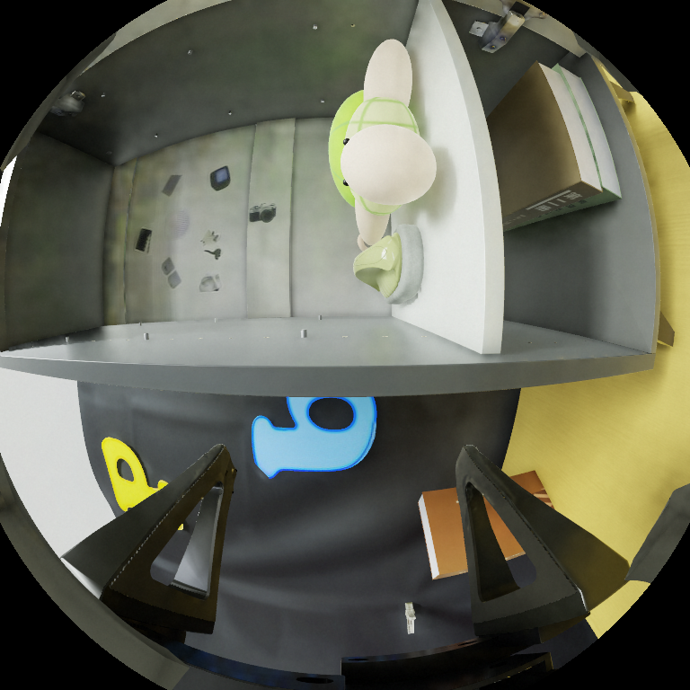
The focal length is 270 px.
Work out how far the book at (603, 199) is from the camera's viewpoint. In centimetres, please.
15.1 cm
Pick the nearer of the surface at (243, 154) and the surface at (424, 147).
the surface at (424, 147)
For this photo, is the surface at (308, 135) or the surface at (508, 356) closer to the camera?
the surface at (508, 356)
So how far away from us is the surface at (250, 403) in this picture in centimetres?
57.2 cm
From the camera, how far is the surface at (633, 292) in centimetres?
14.4 cm
what is distance between the surface at (633, 292) and the book at (603, 199)
In centimetres, please.
10.0 cm
